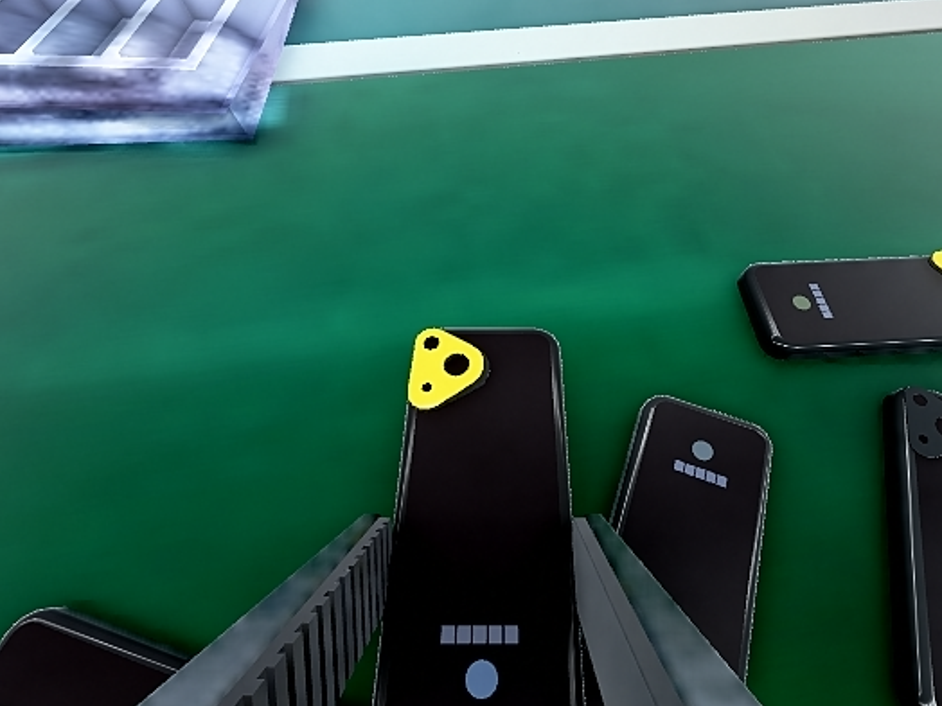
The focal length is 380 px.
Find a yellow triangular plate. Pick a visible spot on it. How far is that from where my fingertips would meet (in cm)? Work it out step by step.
Where the fingertips would meet: pixel (482, 552), depth ≈ 10.0 cm
Yellow triangular plate: pixel (425, 369), depth ≈ 11.5 cm
Forward = object depth - fingertip depth = 11.5 - 10.0 = 1.5 cm
Right of the fingertips ≈ -1.8 cm
Down from the fingertips ≈ -4.9 cm
Distance = sqrt(forward^2 + right^2 + down^2) = sqrt(1.5^2 + (-1.8)^2 + (-4.9)^2) = 5.4 cm
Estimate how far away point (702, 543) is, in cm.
12.3
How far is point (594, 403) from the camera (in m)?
0.152
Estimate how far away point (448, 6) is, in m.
0.273
